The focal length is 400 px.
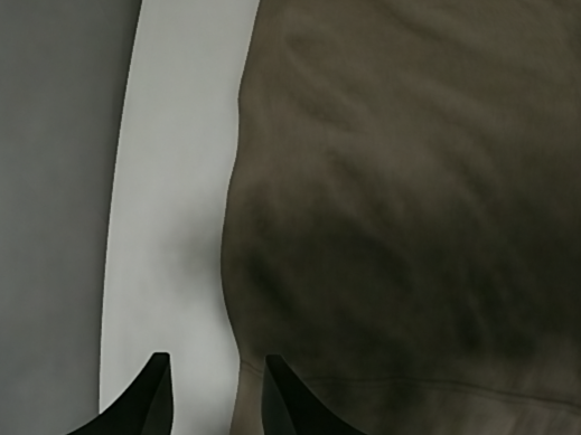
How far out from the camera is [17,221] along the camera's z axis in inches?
5.41

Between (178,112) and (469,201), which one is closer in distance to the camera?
(469,201)

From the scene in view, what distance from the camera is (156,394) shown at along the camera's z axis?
0.090 metres

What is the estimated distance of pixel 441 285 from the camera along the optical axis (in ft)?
0.476

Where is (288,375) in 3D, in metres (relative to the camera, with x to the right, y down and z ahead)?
(0.000, 0.043, 0.104)

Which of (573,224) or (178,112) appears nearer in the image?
(573,224)

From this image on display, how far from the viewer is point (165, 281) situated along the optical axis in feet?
0.578

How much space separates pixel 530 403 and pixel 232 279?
132 millimetres

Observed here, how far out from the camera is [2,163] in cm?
12.9

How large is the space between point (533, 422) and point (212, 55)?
21.5 cm

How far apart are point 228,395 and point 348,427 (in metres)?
0.101

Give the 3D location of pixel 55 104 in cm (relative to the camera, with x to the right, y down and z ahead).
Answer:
(-10.5, -5.6, 15.7)

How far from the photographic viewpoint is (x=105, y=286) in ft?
0.602

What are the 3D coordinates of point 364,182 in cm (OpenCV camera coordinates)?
(3.0, -1.4, 15.8)

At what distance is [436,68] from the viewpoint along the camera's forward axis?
6.04 inches

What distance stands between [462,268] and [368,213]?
0.141ft

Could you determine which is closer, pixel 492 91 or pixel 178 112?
pixel 492 91

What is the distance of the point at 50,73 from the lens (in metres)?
0.152

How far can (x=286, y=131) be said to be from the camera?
16.6 centimetres

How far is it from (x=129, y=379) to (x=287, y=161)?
0.428 feet

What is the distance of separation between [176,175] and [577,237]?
17.7 cm
